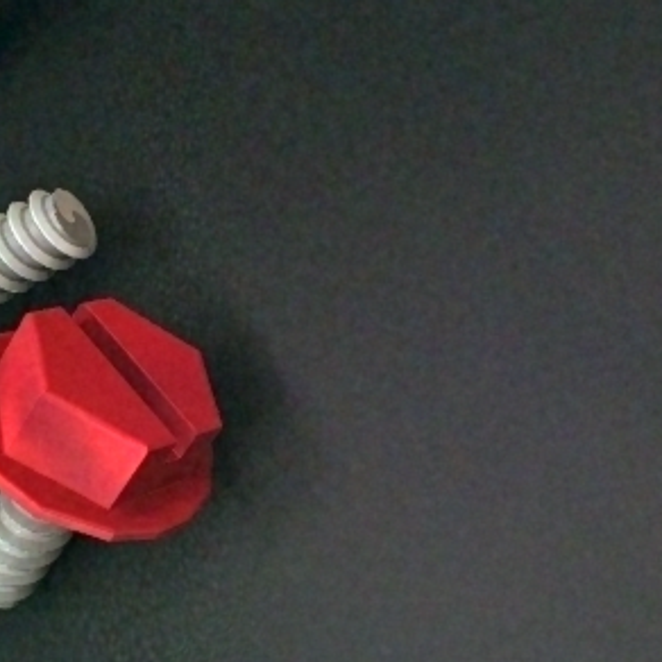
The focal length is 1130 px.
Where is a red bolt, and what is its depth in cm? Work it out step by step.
Pixel: (116, 429)
Endpoints: (17, 331), (115, 541)
Size in pixels = sqrt((115 - 17)**2 + (541 - 331)**2) = 232 px
Actual size ~ 2.9 cm
Distance from the camera = focal length * actual size / size in pixels = 1130 * 2.9 / 232 = 14.1 cm
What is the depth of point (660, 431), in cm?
14.0
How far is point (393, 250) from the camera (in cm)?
16.3
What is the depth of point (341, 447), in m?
0.16
